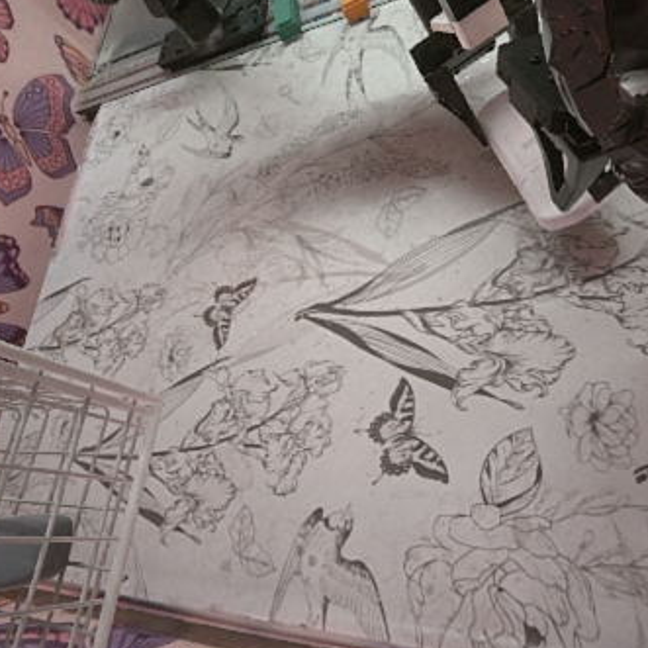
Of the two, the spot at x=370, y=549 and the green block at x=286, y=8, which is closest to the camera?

That's the spot at x=370, y=549.

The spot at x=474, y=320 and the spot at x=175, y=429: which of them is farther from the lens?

The spot at x=175, y=429 lies farther out.

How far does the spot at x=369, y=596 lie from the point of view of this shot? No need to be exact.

0.41 metres from the camera.

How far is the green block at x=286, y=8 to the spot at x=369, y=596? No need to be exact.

Roughly 0.71 metres.

